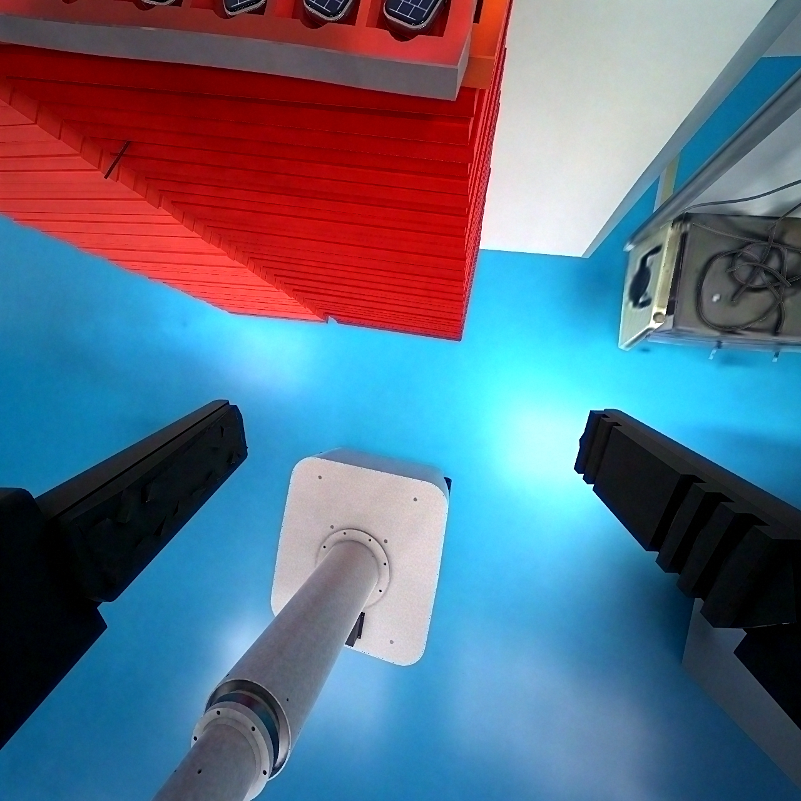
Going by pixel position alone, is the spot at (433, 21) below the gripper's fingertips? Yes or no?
no
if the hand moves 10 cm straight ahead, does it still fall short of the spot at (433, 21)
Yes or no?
yes
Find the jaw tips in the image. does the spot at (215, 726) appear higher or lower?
lower
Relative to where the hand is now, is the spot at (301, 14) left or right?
left
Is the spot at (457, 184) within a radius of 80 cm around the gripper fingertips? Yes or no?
yes
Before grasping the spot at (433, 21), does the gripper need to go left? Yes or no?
no
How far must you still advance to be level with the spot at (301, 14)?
29.2 cm
